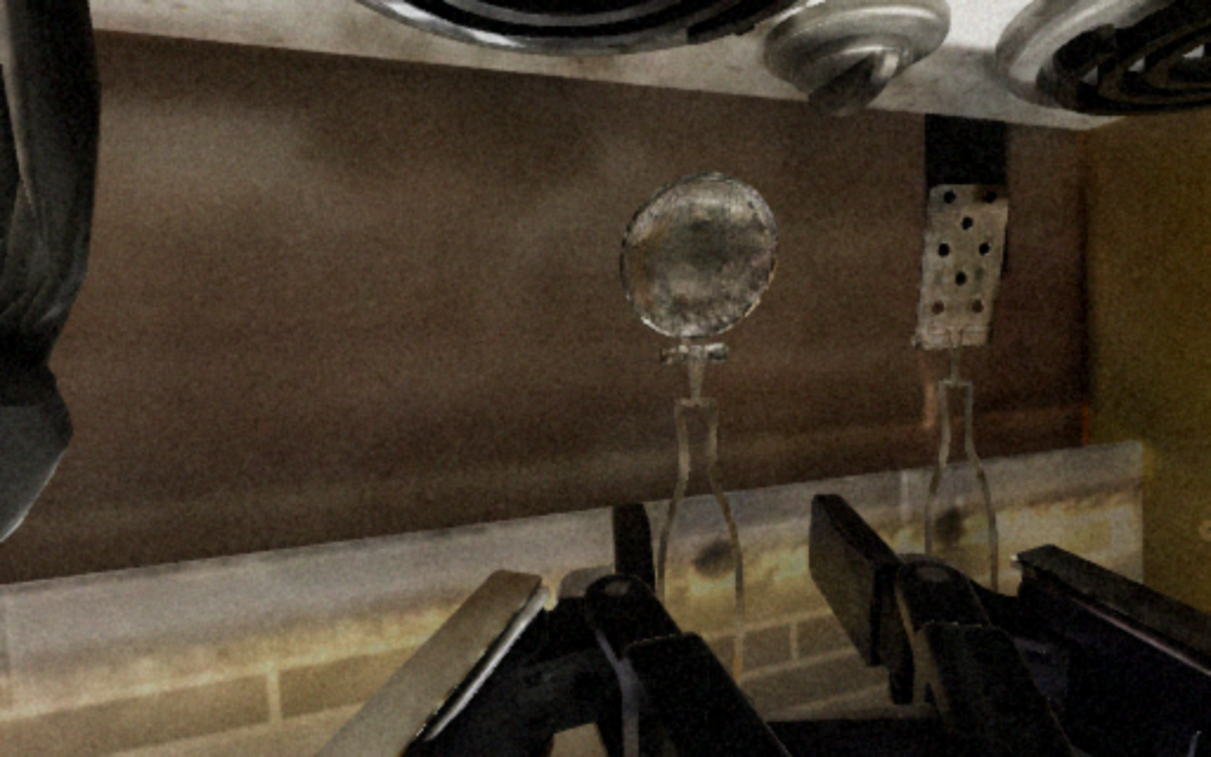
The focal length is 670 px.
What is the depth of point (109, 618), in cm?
17.0
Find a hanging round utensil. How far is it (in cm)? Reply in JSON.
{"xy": [677, 242], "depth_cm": 18.4}
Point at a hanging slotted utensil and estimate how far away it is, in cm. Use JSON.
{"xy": [949, 327], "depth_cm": 21.8}
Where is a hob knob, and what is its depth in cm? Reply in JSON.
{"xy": [836, 65], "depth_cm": 20.1}
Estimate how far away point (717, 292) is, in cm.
19.1
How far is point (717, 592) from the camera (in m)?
0.23
